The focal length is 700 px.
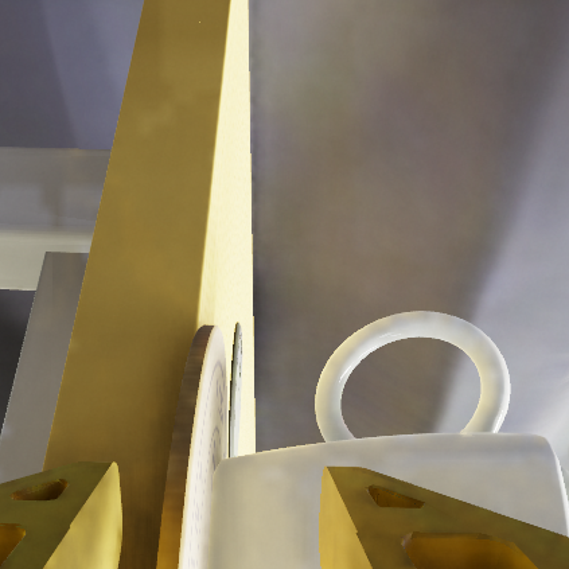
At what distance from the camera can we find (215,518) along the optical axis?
0.135m

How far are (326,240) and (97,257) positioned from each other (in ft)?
1.545

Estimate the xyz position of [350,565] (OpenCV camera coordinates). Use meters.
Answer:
(0.007, 0.030, 0.077)

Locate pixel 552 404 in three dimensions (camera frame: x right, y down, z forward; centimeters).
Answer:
(23.9, 10.8, 66.8)

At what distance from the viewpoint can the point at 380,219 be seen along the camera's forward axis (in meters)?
0.569

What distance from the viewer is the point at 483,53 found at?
43.8 cm

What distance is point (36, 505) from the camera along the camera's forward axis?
0.248 ft

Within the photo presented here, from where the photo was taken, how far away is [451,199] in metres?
0.520

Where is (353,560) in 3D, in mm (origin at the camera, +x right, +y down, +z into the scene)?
(7, 28, 74)

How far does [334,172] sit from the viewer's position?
1.809ft

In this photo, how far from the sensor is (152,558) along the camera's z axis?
0.375 feet

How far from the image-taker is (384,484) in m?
0.086

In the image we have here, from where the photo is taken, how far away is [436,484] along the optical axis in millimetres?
131
